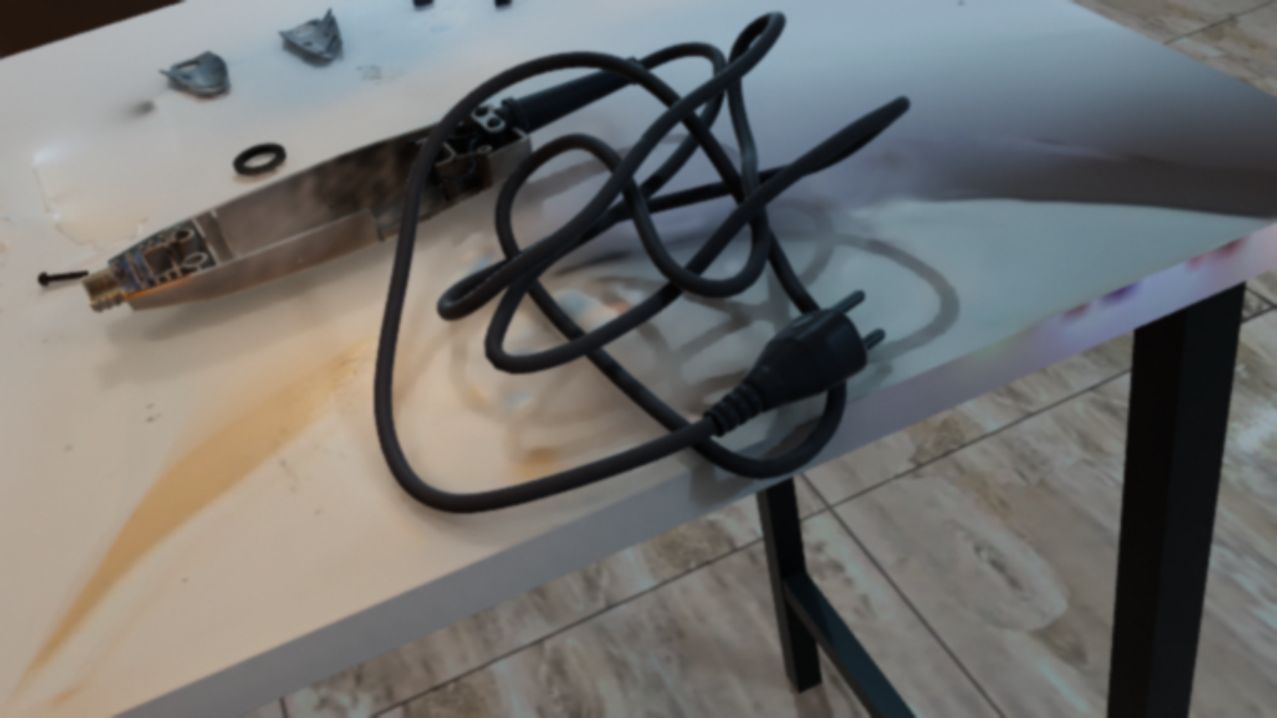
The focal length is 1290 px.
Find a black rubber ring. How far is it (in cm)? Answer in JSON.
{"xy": [263, 168], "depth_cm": 53.5}
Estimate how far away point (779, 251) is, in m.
0.390
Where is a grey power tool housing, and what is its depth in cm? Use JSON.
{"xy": [210, 246], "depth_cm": 44.5}
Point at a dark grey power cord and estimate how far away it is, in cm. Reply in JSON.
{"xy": [807, 361], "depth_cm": 34.4}
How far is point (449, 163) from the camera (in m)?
0.466
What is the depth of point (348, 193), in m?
0.486
